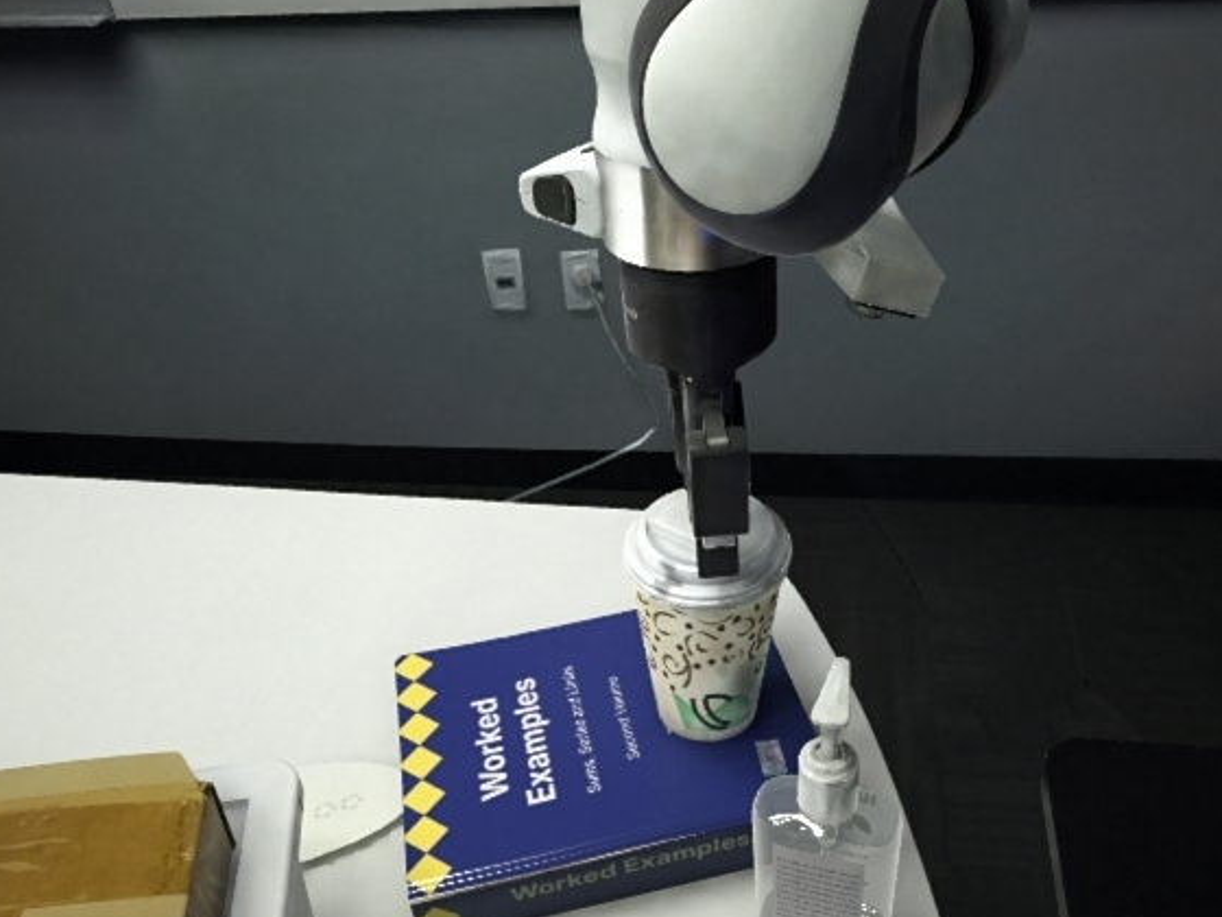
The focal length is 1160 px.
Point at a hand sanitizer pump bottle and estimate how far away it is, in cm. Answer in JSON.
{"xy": [812, 896], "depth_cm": 57.4}
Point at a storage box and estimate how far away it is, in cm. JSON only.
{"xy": [256, 883], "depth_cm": 52.7}
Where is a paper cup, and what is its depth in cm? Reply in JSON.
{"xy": [710, 691], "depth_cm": 65.4}
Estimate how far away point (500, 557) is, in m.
0.905
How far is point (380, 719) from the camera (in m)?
0.771
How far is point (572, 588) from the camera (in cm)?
87.0
